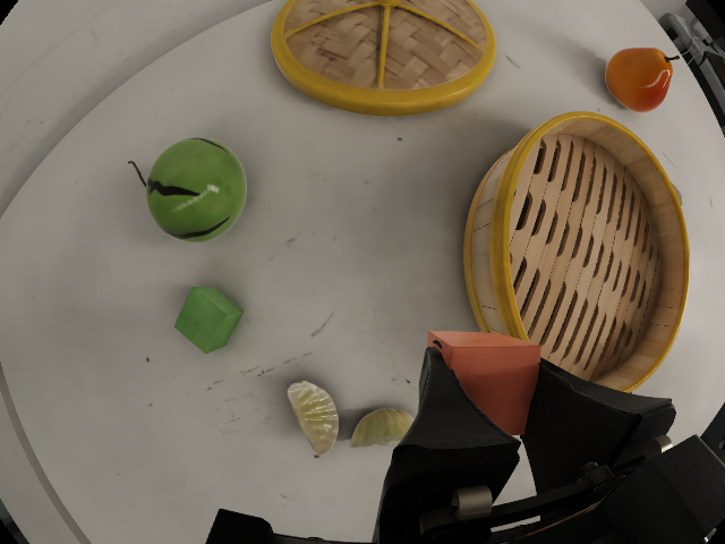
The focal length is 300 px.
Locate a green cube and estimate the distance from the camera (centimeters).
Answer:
(202,305), 19.0 centimeters

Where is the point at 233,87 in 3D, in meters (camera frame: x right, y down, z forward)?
(-0.121, -0.173, 0.230)

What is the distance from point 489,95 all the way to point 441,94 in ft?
0.195

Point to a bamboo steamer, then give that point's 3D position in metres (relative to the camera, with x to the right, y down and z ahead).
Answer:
[657, 333], at (0.265, 0.055, 0.175)

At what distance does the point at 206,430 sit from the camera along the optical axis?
8.63 inches

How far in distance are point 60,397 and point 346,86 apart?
479 millimetres

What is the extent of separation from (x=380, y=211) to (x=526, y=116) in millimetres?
171

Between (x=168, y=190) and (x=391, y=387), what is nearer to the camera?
(x=168, y=190)

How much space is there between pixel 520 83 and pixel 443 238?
0.186 meters

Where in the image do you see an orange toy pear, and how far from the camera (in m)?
(637, 79), 0.177 m

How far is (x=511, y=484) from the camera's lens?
21.5cm

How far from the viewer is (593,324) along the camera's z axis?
194 millimetres

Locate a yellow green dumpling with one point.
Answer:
[381,428]

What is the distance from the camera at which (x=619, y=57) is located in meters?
0.185

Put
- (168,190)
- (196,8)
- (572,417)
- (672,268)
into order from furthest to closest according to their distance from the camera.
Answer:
(196,8) > (672,268) > (168,190) > (572,417)

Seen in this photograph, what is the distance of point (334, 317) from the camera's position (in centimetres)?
22.2

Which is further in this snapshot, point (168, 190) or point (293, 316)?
point (293, 316)

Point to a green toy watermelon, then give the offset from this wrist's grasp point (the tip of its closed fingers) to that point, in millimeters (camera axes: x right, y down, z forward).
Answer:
[182,178], offset (-152, -93, 38)

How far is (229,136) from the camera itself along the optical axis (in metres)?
0.228

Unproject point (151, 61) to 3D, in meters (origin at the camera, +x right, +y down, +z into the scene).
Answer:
(-0.250, -0.249, 0.233)

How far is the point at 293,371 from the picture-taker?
0.221 metres

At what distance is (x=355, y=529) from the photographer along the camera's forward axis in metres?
0.215
